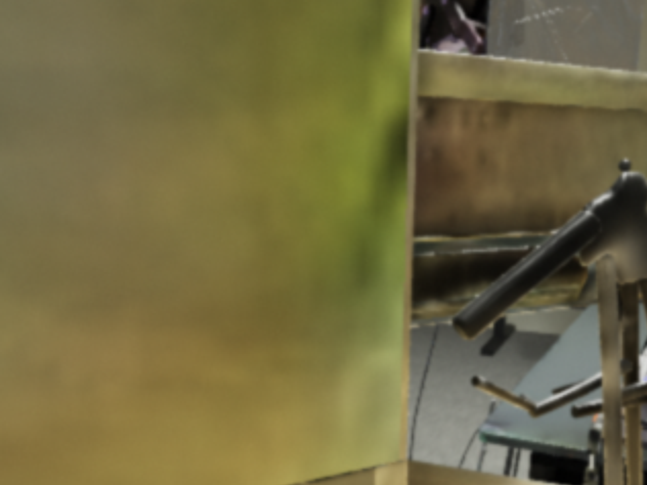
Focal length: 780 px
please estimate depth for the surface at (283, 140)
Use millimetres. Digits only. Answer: 450
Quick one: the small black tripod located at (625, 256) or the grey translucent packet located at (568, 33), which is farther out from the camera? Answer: grey translucent packet
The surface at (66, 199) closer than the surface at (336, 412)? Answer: yep
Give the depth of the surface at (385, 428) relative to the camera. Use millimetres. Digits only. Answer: 506
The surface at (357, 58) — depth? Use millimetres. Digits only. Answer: 464
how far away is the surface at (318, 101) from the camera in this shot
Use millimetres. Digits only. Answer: 456
